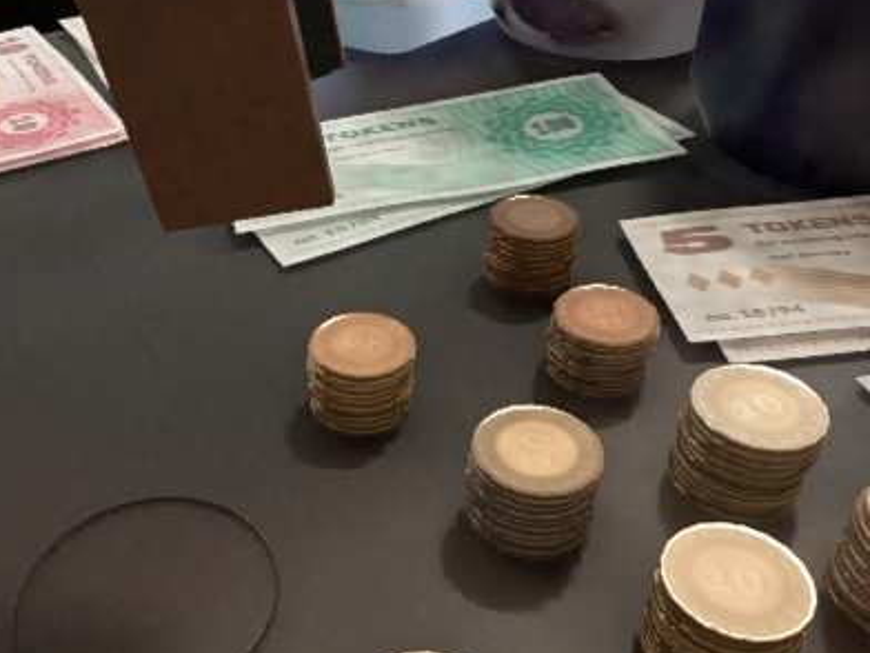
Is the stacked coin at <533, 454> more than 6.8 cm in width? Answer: No.
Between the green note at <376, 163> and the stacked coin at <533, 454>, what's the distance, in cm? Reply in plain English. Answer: They're about 17.2 cm apart.
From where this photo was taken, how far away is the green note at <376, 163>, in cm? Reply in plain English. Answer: About 36.0 cm.
